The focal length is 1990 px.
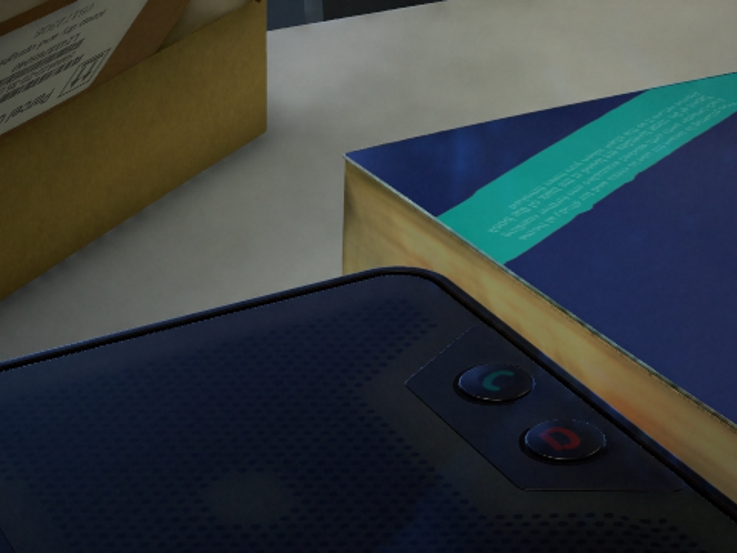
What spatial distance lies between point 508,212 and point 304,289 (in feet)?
0.303

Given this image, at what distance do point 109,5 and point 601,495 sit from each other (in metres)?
0.230

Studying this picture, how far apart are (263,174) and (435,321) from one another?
254 millimetres

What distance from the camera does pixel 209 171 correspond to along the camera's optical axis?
0.585 metres

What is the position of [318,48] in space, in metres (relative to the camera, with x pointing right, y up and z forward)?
(-0.017, 0.078, 0.682)

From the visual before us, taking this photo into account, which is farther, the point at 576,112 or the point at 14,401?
the point at 576,112

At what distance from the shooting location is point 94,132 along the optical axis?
529 mm

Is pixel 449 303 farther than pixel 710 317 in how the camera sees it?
No

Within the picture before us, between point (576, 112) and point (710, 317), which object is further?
point (576, 112)

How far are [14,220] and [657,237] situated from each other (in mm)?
176

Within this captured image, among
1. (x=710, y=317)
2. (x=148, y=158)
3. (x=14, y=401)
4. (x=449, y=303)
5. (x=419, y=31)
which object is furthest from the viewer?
(x=419, y=31)

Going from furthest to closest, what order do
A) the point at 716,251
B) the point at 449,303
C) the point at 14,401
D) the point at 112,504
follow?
1. the point at 716,251
2. the point at 449,303
3. the point at 14,401
4. the point at 112,504

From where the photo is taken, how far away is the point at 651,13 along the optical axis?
702 mm

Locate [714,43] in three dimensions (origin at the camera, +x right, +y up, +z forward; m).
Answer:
(0.117, 0.078, 0.669)

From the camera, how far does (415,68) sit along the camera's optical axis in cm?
65.9

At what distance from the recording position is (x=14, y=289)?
514mm

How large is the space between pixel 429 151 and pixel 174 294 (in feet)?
0.295

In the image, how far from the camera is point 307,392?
313 mm

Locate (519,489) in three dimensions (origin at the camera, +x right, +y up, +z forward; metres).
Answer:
(0.022, -0.030, 0.285)

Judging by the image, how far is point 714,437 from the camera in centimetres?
35.2

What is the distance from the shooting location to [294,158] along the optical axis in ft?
1.939

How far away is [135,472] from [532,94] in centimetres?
36.0

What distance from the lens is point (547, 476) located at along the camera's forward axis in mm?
288
